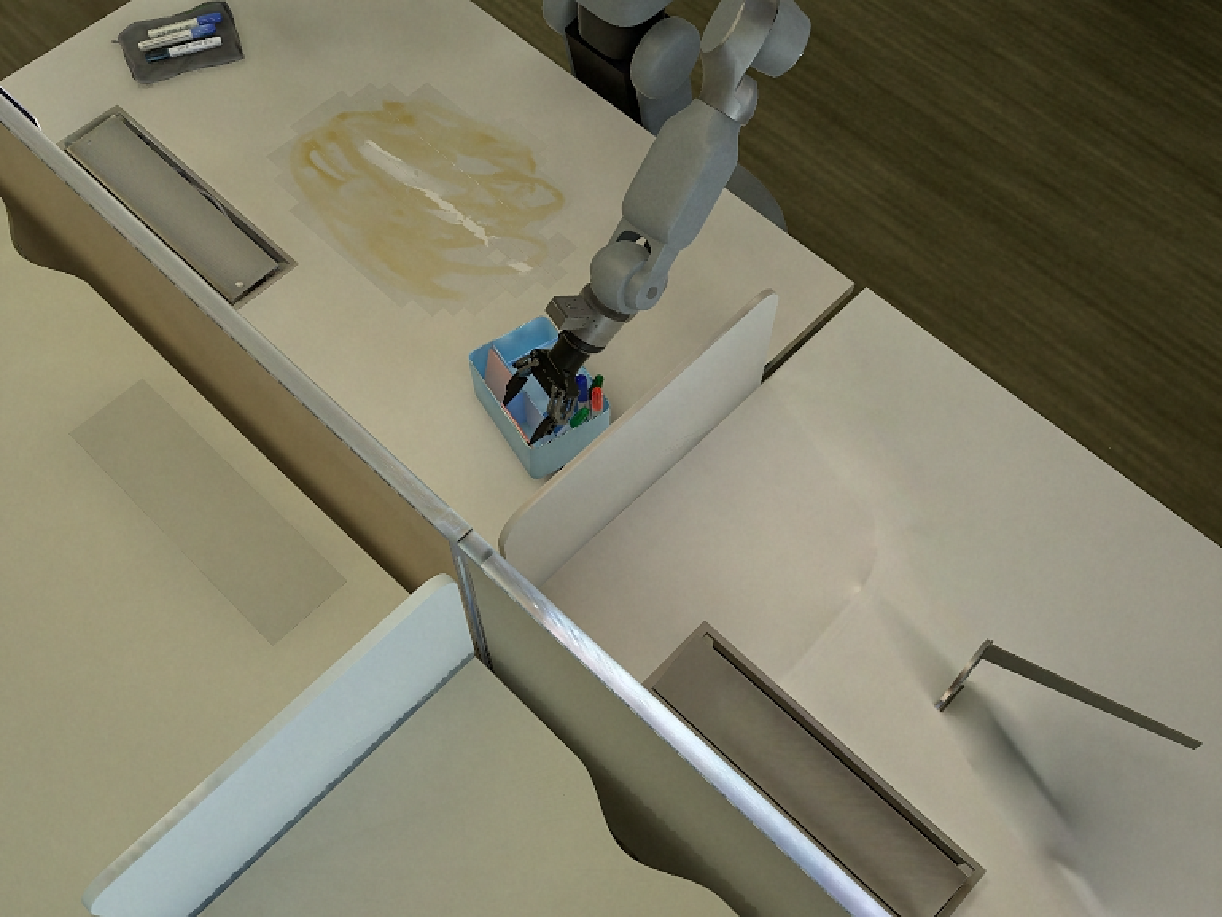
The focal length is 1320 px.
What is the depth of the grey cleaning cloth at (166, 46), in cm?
234.2
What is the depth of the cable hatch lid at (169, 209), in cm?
234.4
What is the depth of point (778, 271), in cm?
219.3
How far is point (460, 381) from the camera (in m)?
2.091
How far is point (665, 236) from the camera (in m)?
1.726
